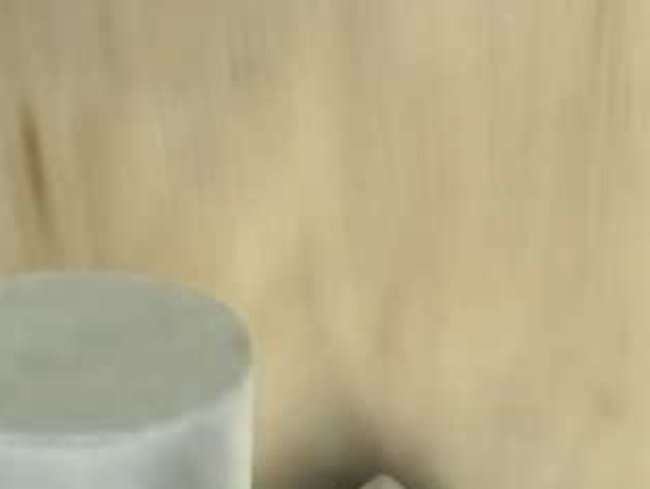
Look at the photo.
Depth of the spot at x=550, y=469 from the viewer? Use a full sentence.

From where the picture was taken, the spot at x=550, y=469 is about 23.0 centimeters away.

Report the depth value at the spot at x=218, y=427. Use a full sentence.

From the lens, the spot at x=218, y=427 is about 11.3 centimeters away.

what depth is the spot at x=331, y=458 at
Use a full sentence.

The camera is separated from the spot at x=331, y=458 by 22.4 centimeters.

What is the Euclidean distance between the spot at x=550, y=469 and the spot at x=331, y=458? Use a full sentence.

The straight-line distance between the spot at x=550, y=469 and the spot at x=331, y=458 is 3.8 centimeters.

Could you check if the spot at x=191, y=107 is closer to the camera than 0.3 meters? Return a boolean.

True

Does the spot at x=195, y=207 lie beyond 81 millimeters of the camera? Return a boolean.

True

